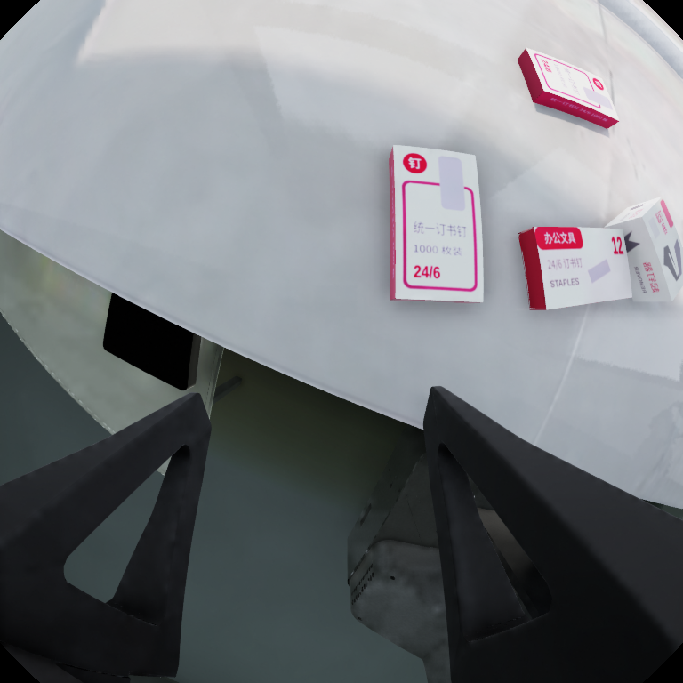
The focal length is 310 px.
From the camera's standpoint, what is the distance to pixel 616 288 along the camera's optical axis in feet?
0.387

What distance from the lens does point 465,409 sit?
0.198 feet

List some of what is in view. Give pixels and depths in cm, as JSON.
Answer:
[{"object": "staple box", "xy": [429, 204], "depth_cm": 11.7}]

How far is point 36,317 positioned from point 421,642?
1.099 metres

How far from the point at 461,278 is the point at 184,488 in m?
0.120

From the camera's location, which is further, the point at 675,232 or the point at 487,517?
the point at 487,517

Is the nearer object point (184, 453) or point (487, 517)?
point (184, 453)

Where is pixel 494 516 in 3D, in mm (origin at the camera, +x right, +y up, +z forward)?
(383, -436, 635)

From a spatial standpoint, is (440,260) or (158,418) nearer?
(158,418)

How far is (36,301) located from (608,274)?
2.640 feet

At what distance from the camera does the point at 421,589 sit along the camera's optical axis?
1.723ft

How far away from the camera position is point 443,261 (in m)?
0.119

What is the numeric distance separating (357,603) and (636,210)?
2.816 feet

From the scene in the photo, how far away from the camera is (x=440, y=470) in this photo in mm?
67

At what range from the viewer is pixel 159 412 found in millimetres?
63

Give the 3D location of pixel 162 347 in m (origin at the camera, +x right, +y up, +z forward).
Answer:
(-0.248, -0.008, 0.387)

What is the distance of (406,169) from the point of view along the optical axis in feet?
0.379

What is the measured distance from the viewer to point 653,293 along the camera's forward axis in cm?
11.4
